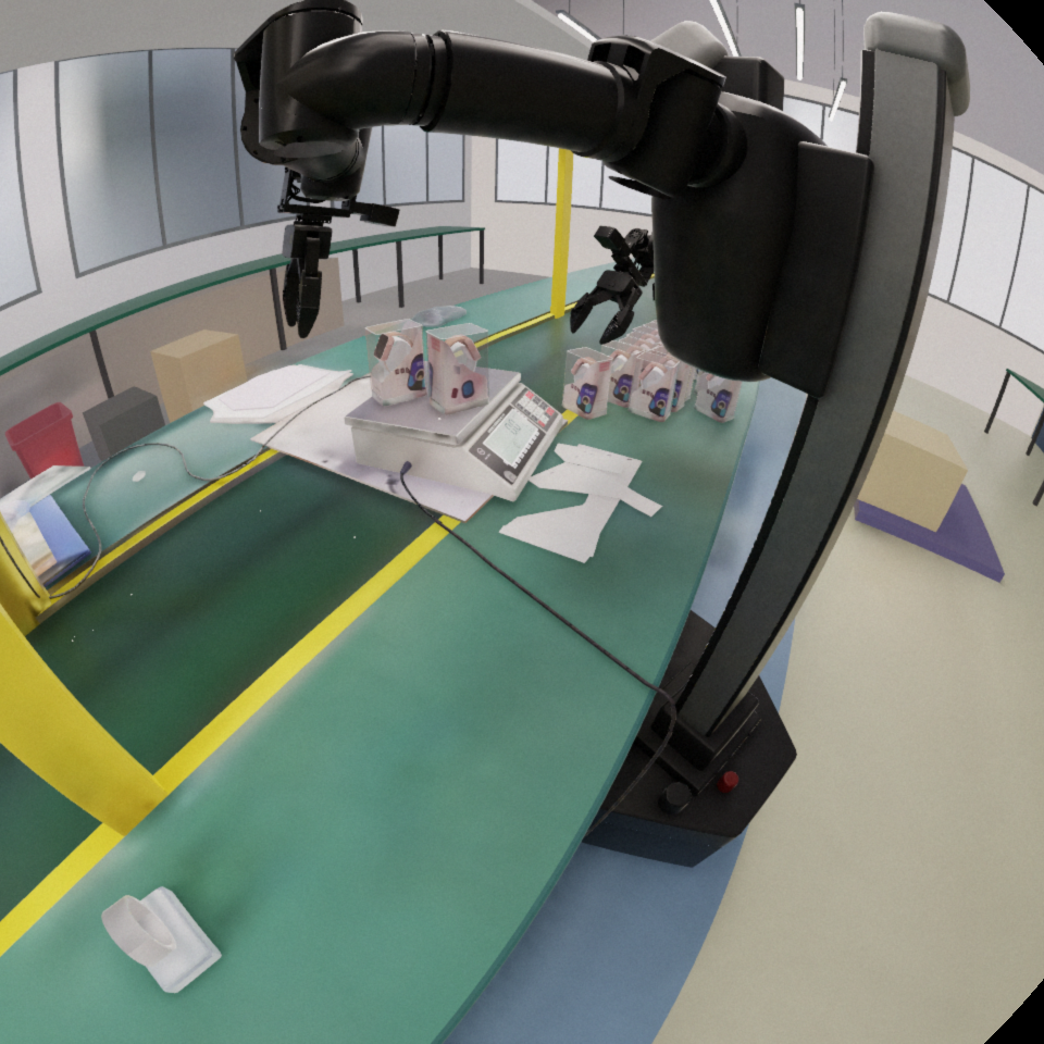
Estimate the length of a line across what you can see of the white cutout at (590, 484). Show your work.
Actual size ≈ 19.8 cm
Edges: (541, 472), (652, 500)
Size in the image = √((652 - 541)² + (500 - 472)²) = 114 px
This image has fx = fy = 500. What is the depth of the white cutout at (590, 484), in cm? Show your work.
Distance from the camera = focal length × actual size / size in the image = 500 × 19.8 / 114 = 86.8 cm
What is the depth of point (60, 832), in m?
0.33
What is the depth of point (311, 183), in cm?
46.5
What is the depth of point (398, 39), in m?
0.21
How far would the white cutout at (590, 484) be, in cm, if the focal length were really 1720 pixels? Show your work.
Distance from the camera = focal length × actual size / size in the image = 1720 × 19.8 / 114 = 298.7 cm
